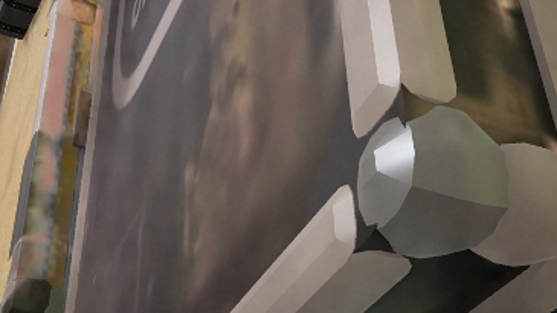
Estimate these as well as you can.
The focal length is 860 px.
Less than 8.6 centimeters between the lens and the point at 177,34? (Y/N) N
Depth reading at the point at 304,45? (Unit: cm) 9.6
Can you measure the dark rectangular pack near 11,14 to the point at 115,87? (Unit: cm) 23.8
